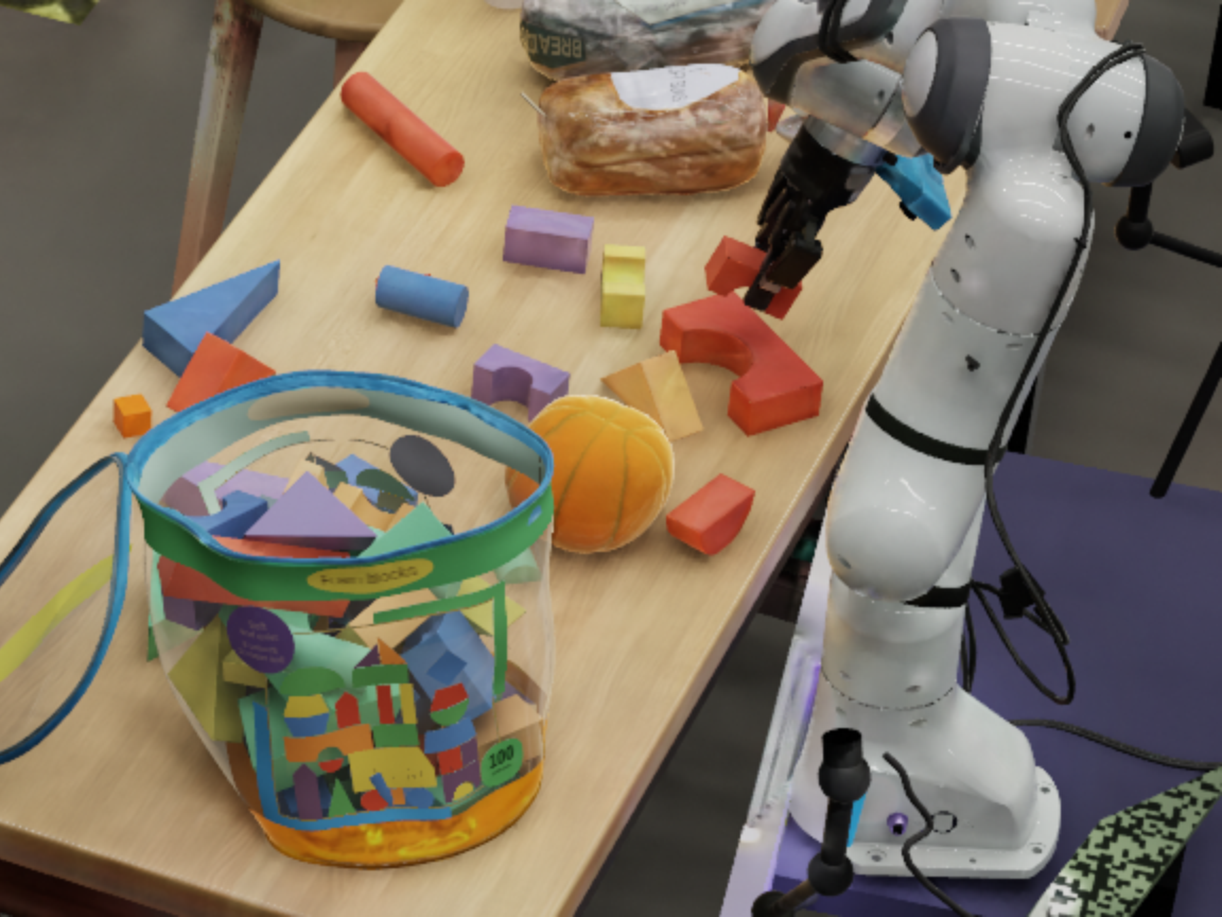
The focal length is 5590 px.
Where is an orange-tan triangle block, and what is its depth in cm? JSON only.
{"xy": [639, 387], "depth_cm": 483.9}
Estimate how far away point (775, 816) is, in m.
4.564
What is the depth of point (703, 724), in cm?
611.3
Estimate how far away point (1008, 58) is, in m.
4.226
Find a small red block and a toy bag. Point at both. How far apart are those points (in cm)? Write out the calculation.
Small red block: pixel (728, 270), depth ≈ 484.0 cm
Toy bag: pixel (412, 665), depth ≈ 427.8 cm
Difference in the image plane ≈ 42.2 cm
Depth difference = 484.0 − 427.8 = 56.2 cm
Straight-line distance = √(difference in the image plane² + depth difference²) = √(42.2² + 56.2²) = 70.3 cm
